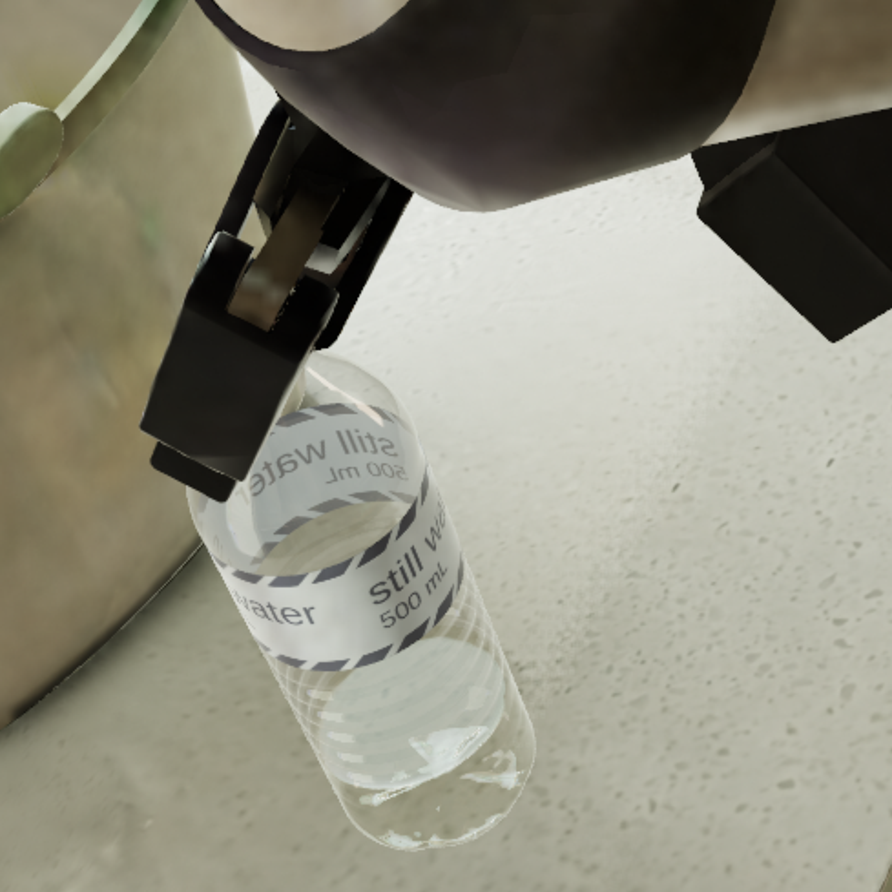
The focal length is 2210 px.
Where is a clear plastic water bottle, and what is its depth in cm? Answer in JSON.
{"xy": [393, 666], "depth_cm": 59.7}
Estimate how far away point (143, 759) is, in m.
0.739
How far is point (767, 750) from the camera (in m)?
0.650
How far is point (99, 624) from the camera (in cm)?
77.0
